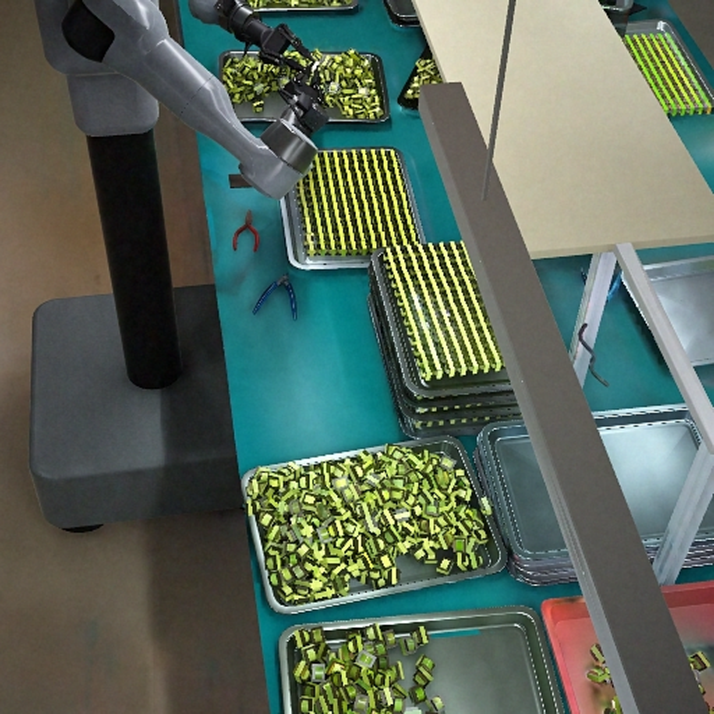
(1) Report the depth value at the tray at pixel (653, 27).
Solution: The depth is 2.89 m.
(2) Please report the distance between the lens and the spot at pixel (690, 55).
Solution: Estimated at 2.78 m.
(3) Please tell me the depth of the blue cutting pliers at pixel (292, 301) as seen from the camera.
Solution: Close to 2.17 m.
